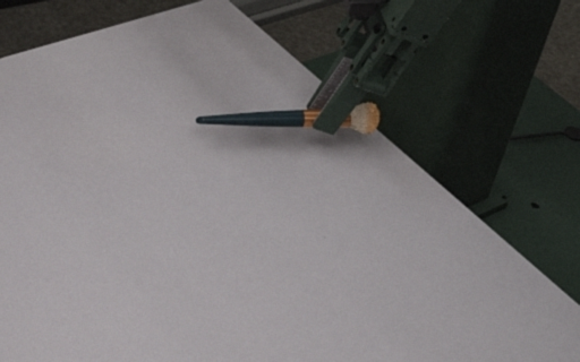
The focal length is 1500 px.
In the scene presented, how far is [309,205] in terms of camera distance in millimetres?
1388

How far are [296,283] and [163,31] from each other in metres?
0.374

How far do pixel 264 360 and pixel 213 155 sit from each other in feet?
0.848

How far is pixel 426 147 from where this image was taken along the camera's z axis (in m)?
1.765

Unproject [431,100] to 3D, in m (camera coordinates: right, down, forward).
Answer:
(0.163, -0.093, 1.734)

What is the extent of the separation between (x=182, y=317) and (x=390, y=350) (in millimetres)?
177

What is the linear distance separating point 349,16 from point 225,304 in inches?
12.29

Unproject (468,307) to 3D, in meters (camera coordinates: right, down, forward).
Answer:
(0.157, 0.111, 1.324)

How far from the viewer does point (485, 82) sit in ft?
5.632

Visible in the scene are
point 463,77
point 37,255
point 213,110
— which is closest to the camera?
point 37,255

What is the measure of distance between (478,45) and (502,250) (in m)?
0.344

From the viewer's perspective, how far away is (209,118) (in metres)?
1.401

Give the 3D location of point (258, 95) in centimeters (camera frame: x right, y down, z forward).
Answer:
(-3.1, -8.5, 150.1)

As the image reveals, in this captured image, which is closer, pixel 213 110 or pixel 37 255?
pixel 37 255

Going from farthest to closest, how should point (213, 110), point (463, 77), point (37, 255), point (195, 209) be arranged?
point (463, 77) > point (213, 110) > point (195, 209) > point (37, 255)

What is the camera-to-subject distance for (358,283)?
1.320 meters

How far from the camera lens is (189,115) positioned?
1.454 metres

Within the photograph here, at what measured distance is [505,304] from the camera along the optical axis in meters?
1.336

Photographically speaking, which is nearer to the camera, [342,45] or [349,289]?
[349,289]

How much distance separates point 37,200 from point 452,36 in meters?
0.565

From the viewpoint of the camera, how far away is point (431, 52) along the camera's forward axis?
171.0 centimetres

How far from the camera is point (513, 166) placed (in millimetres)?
1989
